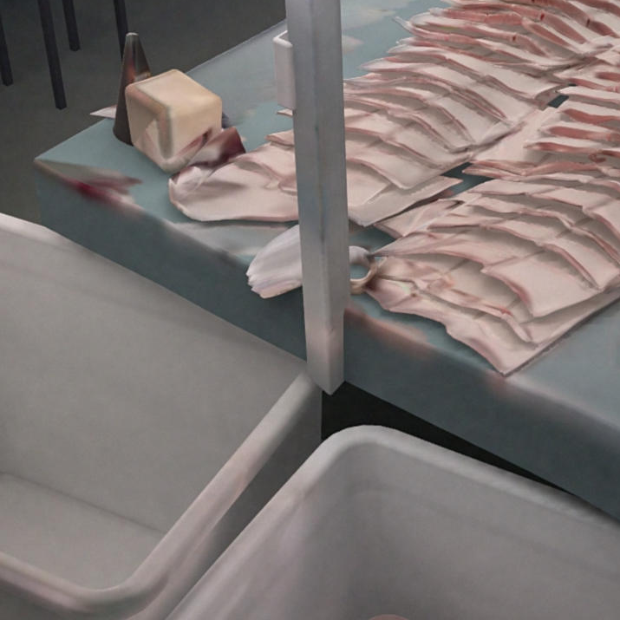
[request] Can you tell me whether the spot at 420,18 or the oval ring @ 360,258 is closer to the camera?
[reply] the oval ring @ 360,258
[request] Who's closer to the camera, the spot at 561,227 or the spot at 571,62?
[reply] the spot at 561,227
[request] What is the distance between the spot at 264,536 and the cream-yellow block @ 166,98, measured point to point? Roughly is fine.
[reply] 2ft
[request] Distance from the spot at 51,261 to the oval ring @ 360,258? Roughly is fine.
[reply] 2ft
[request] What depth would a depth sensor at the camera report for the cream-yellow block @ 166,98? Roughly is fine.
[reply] 7ft
